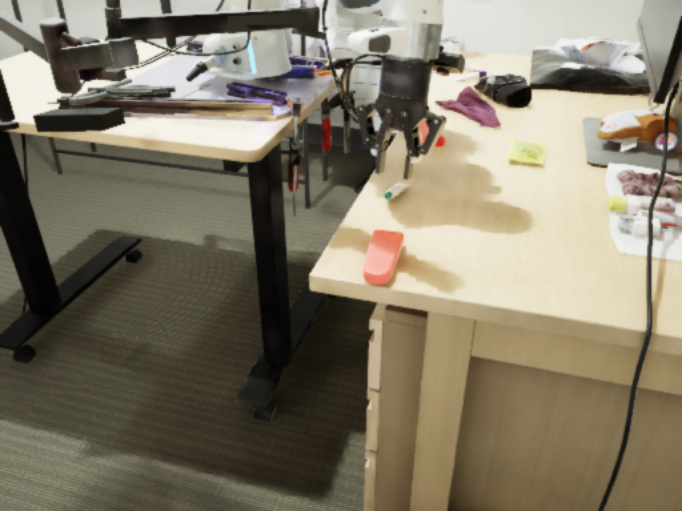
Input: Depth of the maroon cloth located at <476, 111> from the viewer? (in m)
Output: 1.25 m
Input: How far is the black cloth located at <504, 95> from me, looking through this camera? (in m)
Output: 1.29 m
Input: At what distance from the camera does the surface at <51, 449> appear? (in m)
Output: 1.48 m
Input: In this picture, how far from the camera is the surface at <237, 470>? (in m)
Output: 1.42 m
